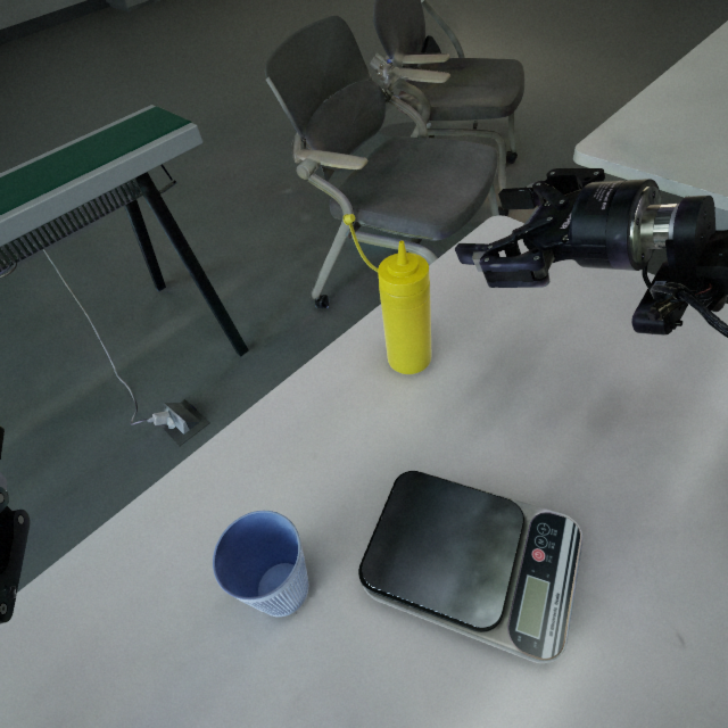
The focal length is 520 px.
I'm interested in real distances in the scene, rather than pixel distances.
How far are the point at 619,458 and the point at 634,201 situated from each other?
32.5 centimetres

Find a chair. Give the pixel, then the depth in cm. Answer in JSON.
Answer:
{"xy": [405, 178], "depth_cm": 160.3}

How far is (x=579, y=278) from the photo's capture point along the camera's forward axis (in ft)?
2.67

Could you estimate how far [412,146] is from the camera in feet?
5.66

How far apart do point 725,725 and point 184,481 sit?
59.7 centimetres

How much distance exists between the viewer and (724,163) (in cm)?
97.1

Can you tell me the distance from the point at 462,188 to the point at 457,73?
32.79 inches

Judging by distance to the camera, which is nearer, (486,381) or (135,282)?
(486,381)

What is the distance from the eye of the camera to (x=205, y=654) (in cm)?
52.4

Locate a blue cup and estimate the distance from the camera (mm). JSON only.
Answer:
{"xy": [272, 579], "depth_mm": 559}

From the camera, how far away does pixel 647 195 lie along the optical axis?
1.375 ft

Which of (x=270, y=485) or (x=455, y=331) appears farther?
(x=455, y=331)

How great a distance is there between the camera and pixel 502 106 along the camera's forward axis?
184.2 cm

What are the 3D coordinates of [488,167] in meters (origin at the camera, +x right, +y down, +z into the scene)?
(0.381, -0.601, 1.589)

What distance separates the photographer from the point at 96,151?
142.5cm

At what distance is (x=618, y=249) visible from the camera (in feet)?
1.39

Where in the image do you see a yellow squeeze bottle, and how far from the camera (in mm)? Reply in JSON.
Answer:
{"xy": [402, 356], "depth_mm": 698}

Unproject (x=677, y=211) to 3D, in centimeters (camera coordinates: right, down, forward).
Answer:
(24.1, -11.8, 39.9)

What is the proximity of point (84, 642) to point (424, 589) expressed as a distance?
36.2 cm

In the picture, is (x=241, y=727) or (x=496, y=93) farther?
(x=496, y=93)
